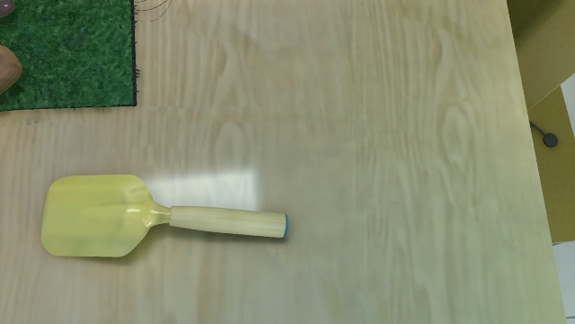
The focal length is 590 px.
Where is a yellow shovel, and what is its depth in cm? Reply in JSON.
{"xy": [125, 202], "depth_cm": 46.5}
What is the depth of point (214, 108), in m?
0.529
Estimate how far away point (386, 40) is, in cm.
57.0
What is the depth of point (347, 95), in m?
0.547
